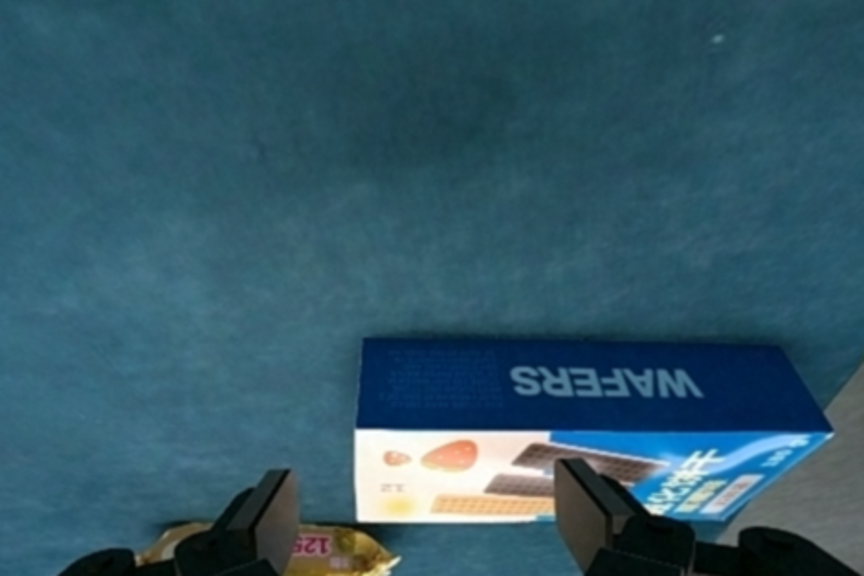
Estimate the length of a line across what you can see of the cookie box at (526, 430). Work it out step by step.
Actual size ≈ 21.0 cm
Opposite edges: (354, 430), (834, 430)
Size in the image = 834 − 354 = 480 px
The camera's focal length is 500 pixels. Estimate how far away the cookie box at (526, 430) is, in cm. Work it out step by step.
Distance from the camera = focal length × actual size ÷ size in the image = 500 × 21.0 ÷ 480 = 21.9 cm
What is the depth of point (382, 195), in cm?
18.7
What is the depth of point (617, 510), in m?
0.108
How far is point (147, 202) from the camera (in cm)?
18.8
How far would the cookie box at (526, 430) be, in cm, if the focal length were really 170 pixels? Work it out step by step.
Distance from the camera = focal length × actual size ÷ size in the image = 170 × 21.0 ÷ 480 = 7.4 cm
